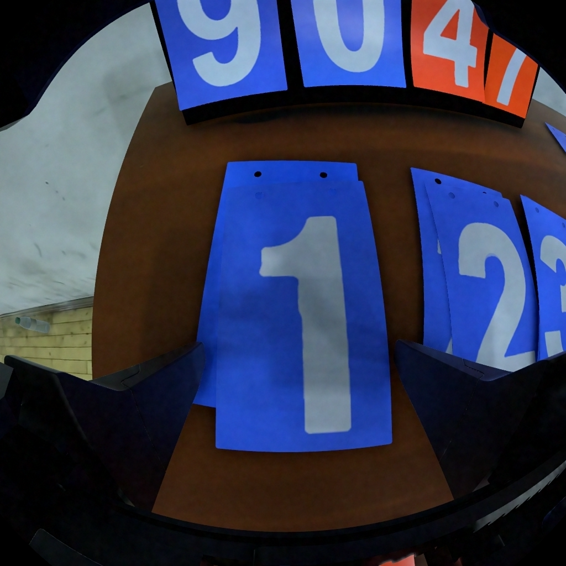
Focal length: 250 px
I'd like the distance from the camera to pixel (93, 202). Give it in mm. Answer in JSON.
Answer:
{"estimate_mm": 404}
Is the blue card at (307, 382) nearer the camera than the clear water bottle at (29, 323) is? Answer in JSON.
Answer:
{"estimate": true}
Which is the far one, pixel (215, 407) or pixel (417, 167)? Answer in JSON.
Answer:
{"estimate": "pixel (417, 167)"}
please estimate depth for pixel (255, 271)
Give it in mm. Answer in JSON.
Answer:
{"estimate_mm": 124}
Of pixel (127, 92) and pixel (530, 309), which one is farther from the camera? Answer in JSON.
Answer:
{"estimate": "pixel (127, 92)"}
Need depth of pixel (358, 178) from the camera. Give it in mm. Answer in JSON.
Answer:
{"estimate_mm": 140}
